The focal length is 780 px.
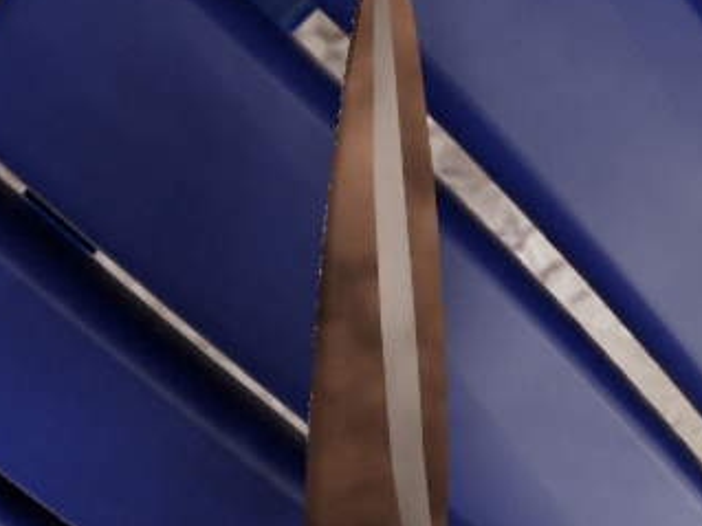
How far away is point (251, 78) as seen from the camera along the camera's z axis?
11.0cm

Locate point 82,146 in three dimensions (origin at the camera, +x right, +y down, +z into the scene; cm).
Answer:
(-4.0, -1.8, 11.3)

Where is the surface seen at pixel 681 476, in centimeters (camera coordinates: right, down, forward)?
(6.2, 3.9, 13.4)

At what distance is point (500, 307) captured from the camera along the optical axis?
12.2 centimetres

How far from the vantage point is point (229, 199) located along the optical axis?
0.381ft

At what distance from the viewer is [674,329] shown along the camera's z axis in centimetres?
12.3

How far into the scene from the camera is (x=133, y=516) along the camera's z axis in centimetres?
13.8

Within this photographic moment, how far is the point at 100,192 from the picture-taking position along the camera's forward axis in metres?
0.116

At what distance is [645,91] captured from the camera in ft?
0.358

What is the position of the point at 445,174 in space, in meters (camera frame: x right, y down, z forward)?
(0.044, -0.042, 0.367)

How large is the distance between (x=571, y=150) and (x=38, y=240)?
0.086 m

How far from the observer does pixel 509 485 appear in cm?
13.4

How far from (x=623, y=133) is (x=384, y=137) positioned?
5.7 cm

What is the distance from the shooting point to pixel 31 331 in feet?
0.408
